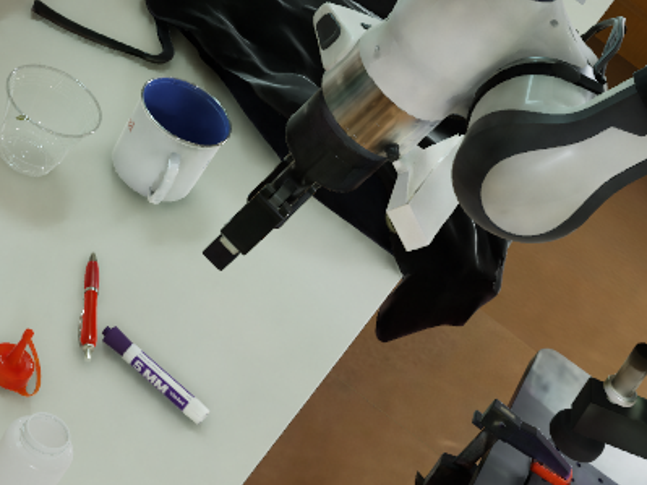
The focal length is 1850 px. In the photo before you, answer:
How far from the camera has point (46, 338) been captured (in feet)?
5.359

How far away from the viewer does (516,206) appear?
1.270 metres

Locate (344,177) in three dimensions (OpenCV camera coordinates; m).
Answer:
(0.016, -0.049, 1.403)

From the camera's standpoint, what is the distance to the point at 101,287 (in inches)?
67.53

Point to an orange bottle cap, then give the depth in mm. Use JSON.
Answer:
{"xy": [4, 370], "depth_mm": 1561}

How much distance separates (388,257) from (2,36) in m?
0.464

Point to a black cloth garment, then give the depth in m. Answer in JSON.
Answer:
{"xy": [268, 42], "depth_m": 2.085}

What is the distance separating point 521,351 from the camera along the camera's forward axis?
331.1cm

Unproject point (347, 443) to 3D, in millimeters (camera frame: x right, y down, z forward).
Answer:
(39, 318, 2915)

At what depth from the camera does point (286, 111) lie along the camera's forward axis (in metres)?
1.953

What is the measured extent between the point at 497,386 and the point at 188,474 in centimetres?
165.6

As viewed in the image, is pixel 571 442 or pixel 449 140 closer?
pixel 571 442

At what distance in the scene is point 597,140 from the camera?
49.14 inches

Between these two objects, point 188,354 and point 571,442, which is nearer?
point 571,442

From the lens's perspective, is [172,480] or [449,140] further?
[172,480]

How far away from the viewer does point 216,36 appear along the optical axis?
203.2cm

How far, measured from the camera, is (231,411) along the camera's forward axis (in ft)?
5.529

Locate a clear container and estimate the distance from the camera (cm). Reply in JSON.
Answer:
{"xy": [38, 106], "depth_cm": 179.8}

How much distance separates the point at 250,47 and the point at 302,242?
0.271 m

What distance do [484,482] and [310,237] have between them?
37.4 cm
